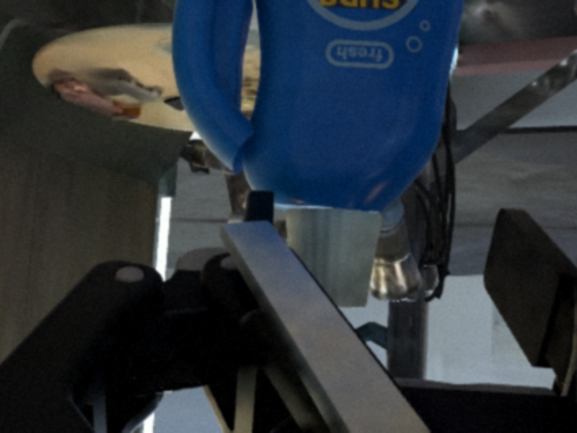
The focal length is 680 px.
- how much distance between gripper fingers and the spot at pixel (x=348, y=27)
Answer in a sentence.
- The distance separating the spot at pixel (x=348, y=27) from the fingertips is 0.051 meters.
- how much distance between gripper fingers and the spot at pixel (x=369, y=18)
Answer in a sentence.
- The distance separating the spot at pixel (x=369, y=18) from the fingertips is 0.052 meters.
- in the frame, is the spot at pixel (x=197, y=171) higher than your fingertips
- Yes.
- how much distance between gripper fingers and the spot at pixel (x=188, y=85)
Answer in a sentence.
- The distance separating the spot at pixel (x=188, y=85) from the fingertips is 0.060 meters.
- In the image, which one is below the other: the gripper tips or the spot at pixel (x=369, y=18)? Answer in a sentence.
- The gripper tips appear below the spot at pixel (x=369, y=18) in the image.
